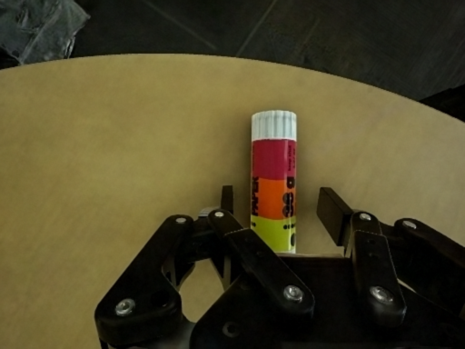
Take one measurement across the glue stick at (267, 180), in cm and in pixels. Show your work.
Actual size ≈ 2.8 cm
Edge pixels: (251, 180), (295, 180)
Size in the image = 295 - 251 = 44 px
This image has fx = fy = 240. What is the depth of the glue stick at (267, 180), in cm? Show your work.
Depth = focal length × actual size / size in the image = 240 × 2.8 / 44 = 15.3 cm
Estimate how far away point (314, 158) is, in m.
0.175
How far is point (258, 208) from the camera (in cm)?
14.9
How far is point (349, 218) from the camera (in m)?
0.129
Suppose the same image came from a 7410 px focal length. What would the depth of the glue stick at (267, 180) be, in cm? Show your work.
Depth = focal length × actual size / size in the image = 7410 × 2.8 / 44 = 471.5 cm
